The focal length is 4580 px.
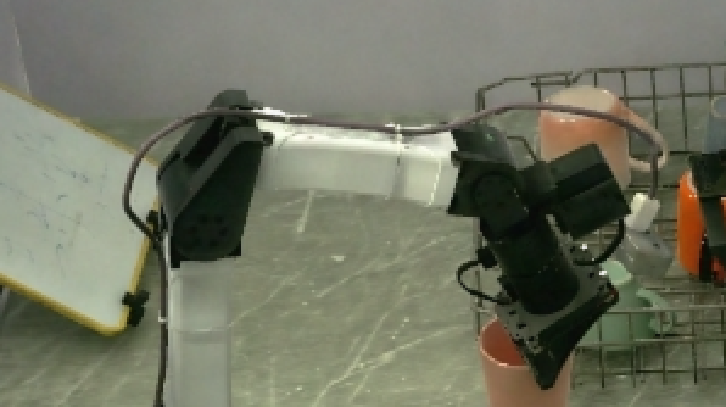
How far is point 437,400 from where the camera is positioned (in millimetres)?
4350

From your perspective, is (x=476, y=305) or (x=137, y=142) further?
(x=137, y=142)

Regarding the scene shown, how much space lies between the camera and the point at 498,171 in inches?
155.71

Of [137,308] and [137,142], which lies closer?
[137,308]

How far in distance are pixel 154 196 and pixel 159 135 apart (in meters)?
0.781

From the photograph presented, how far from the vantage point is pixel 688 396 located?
4.316 meters

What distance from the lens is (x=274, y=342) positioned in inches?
175.57

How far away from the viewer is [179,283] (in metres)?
3.961

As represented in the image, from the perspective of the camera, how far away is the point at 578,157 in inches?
157.72

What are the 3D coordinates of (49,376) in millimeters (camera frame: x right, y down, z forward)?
(-303, 168, 4449)

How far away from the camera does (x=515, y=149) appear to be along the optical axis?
4709 millimetres

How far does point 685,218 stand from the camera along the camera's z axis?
444.6 cm

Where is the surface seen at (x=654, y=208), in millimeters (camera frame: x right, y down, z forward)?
(260, 4, 4096)

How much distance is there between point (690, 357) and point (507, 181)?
484 mm

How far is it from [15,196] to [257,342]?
0.945 feet

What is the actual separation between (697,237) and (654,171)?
37.4 cm
